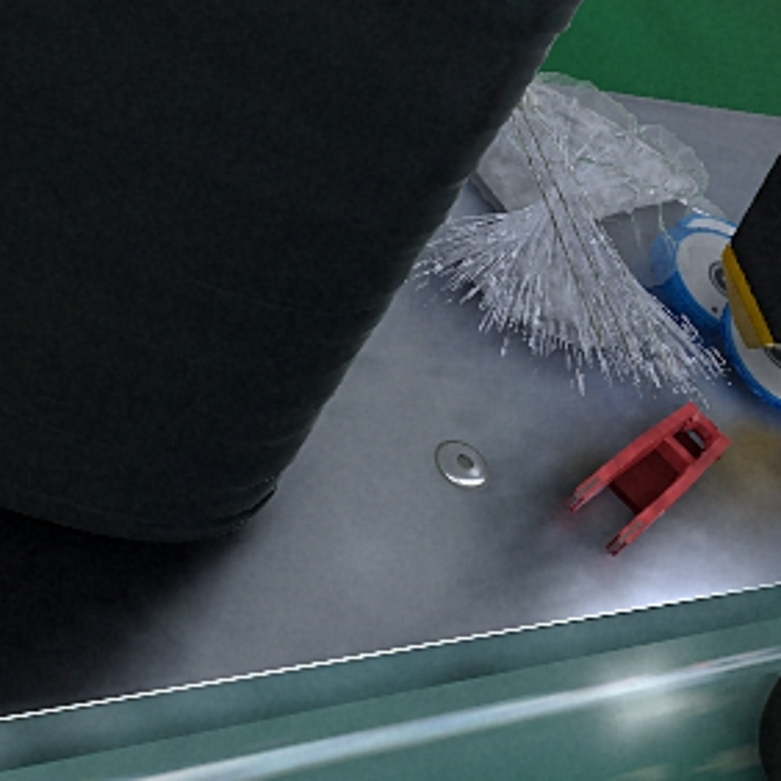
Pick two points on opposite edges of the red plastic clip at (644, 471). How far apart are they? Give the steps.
Physical size ≈ 2.1 cm
Endpoints: (623, 449), (673, 501)
Size in the image = √((673 - 623)² + (501 - 449)²) = 72 px
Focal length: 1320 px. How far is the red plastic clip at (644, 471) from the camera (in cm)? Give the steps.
Depth = focal length × physical size / size in the image = 1320 × 2.1 / 72 = 38.5 cm
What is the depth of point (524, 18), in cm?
20.0
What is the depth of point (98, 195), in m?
0.225
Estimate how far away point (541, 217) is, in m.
0.439
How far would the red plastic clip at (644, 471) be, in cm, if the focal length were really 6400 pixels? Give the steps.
Depth = focal length × physical size / size in the image = 6400 × 2.1 / 72 = 186.7 cm
